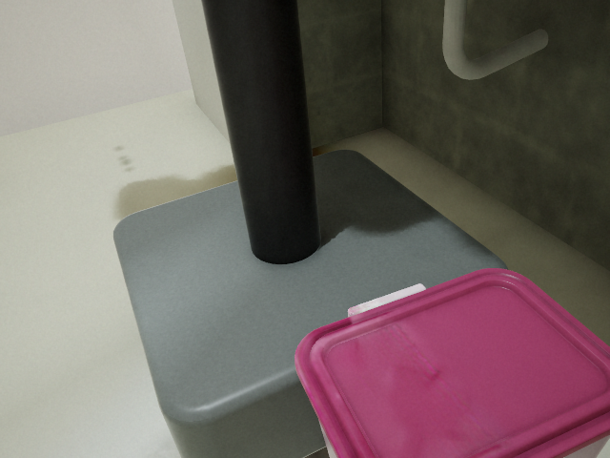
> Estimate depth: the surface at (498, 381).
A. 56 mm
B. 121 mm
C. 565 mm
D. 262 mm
C.
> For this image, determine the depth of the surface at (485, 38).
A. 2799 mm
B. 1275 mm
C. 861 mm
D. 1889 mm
B.
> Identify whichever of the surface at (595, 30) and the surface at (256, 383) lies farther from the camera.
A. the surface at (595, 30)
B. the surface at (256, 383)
A.
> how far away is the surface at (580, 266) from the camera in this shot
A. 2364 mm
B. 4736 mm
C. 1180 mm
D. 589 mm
C.
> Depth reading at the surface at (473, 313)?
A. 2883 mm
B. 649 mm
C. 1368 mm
B.
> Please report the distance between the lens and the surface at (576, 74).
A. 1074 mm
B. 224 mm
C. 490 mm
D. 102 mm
A.
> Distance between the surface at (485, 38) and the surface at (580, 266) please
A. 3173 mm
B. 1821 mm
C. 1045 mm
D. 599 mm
D.
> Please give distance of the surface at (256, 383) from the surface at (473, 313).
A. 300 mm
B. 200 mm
A.
